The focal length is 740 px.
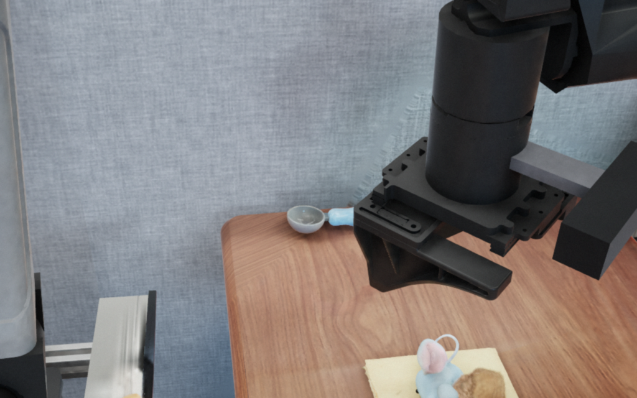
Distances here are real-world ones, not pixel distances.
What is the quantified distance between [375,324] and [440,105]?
0.833 ft

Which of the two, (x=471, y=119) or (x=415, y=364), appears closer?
(x=471, y=119)

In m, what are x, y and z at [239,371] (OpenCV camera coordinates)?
(-0.061, 0.132, 0.563)

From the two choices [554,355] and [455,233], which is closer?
[455,233]

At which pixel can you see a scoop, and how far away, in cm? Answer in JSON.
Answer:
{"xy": [304, 214], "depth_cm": 71.5}

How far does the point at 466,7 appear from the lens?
37.1 centimetres

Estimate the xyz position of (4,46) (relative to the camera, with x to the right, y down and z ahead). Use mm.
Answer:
(-125, -61, 294)

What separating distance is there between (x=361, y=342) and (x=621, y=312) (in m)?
0.225

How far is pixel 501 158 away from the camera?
406 mm

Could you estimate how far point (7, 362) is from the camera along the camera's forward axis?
1.191ft

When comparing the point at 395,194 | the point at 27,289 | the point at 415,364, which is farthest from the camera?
the point at 415,364

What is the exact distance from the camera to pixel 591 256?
0.363 m

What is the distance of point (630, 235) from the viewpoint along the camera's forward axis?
39.0cm

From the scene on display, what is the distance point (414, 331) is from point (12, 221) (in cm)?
35.4

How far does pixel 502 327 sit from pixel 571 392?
0.252 feet

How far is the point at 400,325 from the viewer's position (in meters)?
0.603

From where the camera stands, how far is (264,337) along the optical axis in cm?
58.8

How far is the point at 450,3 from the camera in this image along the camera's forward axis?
15.63 inches
